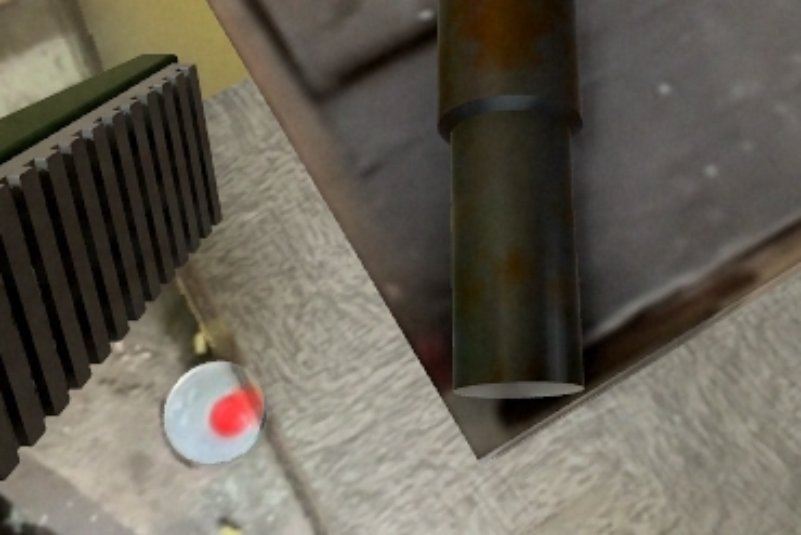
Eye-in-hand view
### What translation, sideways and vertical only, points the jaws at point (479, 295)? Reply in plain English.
Move the gripper 0.010 meters left and 0.048 meters down.

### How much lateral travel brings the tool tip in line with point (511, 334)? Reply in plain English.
From here, 0.003 meters left.

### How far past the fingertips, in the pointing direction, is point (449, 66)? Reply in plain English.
Point (449, 66) is 0.067 meters ahead.

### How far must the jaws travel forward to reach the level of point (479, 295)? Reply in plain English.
Roughly 0.030 meters ahead of the tips.

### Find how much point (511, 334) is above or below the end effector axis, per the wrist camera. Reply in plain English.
0.053 meters down in the wrist view.

